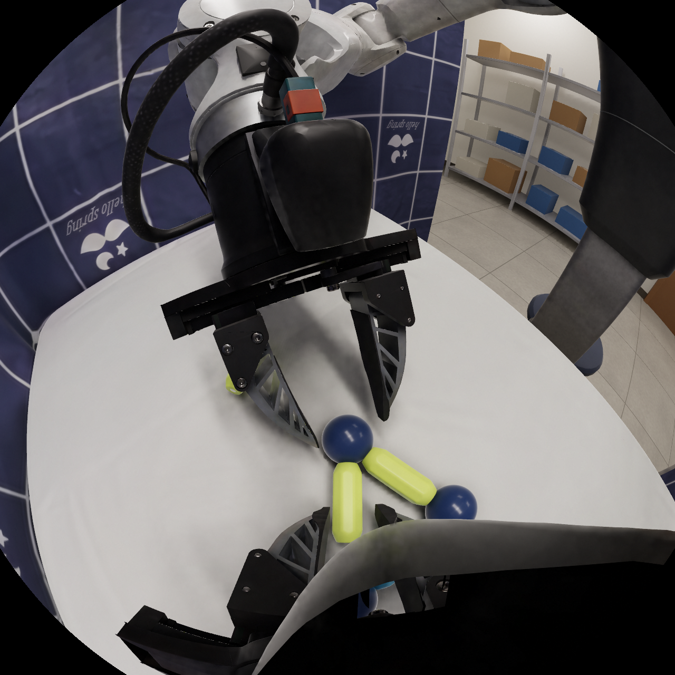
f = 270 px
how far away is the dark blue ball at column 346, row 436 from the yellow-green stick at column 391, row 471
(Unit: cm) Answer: About 3.6 cm.
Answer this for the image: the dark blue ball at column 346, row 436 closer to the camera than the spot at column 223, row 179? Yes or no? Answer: No.
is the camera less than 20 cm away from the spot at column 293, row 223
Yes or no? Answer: Yes.
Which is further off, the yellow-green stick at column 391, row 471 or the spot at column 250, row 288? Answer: The yellow-green stick at column 391, row 471 is more distant.
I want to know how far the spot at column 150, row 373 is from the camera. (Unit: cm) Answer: 22.3 cm, roughly.
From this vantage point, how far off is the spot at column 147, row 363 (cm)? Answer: Depth: 23.0 cm.
